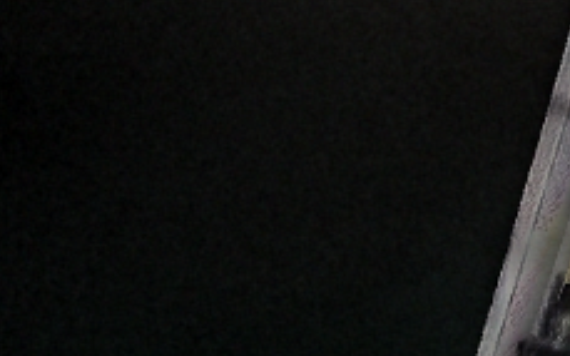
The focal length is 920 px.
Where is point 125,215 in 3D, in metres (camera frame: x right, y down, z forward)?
(-0.032, 0.007, 0.184)

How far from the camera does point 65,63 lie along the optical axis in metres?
0.17

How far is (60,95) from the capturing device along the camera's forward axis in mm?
169

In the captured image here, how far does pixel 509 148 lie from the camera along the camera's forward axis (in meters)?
0.21

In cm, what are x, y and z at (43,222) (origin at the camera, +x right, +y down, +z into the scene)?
(-4.7, 0.9, 17.8)

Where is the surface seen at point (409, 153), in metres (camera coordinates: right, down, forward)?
(0.027, -0.006, 0.203)

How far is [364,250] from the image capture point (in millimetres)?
209

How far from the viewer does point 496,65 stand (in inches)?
7.95

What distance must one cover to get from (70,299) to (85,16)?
59 millimetres

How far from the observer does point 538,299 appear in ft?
0.76

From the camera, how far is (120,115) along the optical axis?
0.17 m

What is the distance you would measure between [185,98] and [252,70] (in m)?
0.01

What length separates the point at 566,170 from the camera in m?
0.22

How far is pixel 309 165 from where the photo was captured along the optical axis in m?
0.20

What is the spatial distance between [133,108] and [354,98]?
0.154 ft

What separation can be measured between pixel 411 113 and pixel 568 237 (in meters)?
0.06
